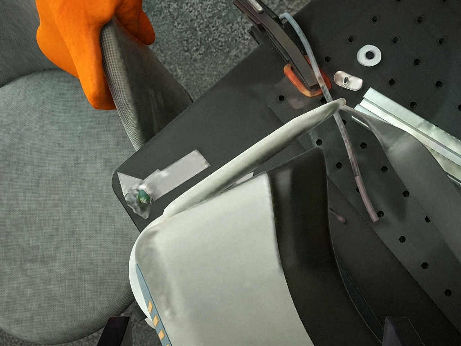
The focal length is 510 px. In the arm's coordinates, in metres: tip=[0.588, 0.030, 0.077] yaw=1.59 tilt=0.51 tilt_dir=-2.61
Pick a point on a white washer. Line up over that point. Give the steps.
White washer: pixel (369, 47)
Going straight down, the gripper lands at: (274, 304)
Gap right in the image ≈ 0.045 m
Gap up in the image ≈ 0.184 m
Image right, in the arm's axes = (cos(yaw), sin(yaw)) = (cos(1.59), sin(1.59)) = (-0.019, 1.000)
Image up, in the arm's axes = (-sin(yaw), cos(yaw)) = (-1.000, -0.019)
Move = gap right × image right + gap up × image up = 0.045 × (-0.019, 1.000) + 0.184 × (-1.000, -0.019) = (-0.185, 0.042) m
Target = tip + move = (0.588, 0.030) + (-0.185, 0.042) = (0.403, 0.072) m
Length of the move = √((-0.185)² + 0.042²) = 0.190 m
Lined up before the move (within 0.02 m)? 0.190 ≥ 0.02, so no
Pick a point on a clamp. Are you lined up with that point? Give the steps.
Clamp: pixel (264, 18)
Going straight down, the gripper lands at: (274, 304)
Gap right in the image ≈ -0.039 m
Gap up in the image ≈ 0.208 m
Image right, in the arm's axes = (cos(yaw), sin(yaw)) = (cos(1.59), sin(1.59)) = (-0.019, 1.000)
Image up, in the arm's axes = (-sin(yaw), cos(yaw)) = (-1.000, -0.019)
Move = gap right × image right + gap up × image up = -0.039 × (-0.019, 1.000) + 0.208 × (-1.000, -0.019) = (-0.207, -0.043) m
Target = tip + move = (0.588, 0.030) + (-0.207, -0.043) = (0.381, -0.013) m
Length of the move = √((-0.207)² + (-0.043)²) = 0.211 m
Lined up (within 0.02 m)? 0.211 ≥ 0.02, so no
